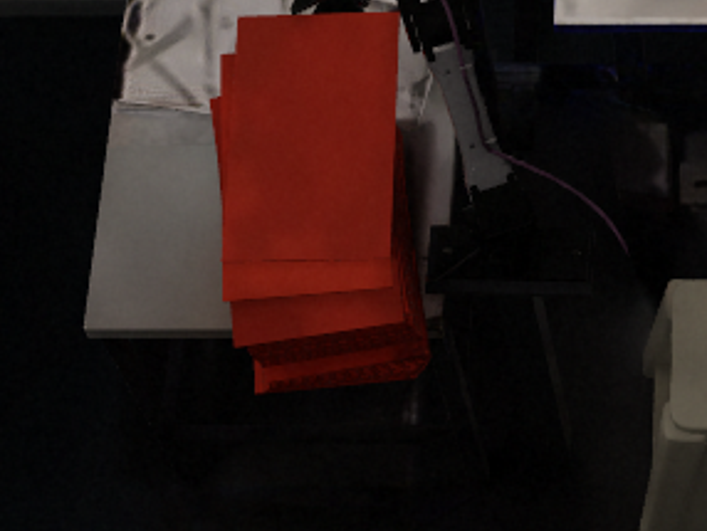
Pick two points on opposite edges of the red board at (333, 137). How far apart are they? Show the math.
Physical span ≈ 22.7 cm
Edge pixels: (230, 134), (395, 140)
Span in pixels = √((395 - 230)² + (140 - 134)²) = 165 px
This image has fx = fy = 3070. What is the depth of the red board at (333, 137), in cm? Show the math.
Distance = focal length · physical span / span in pixels = 3070 · 22.7 / 165 = 422.4 cm
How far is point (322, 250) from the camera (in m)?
4.09
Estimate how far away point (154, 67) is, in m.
4.43
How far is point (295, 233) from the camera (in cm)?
410.1
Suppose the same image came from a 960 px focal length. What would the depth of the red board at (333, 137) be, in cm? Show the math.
Distance = focal length · physical span / span in pixels = 960 · 22.7 / 165 = 132.1 cm
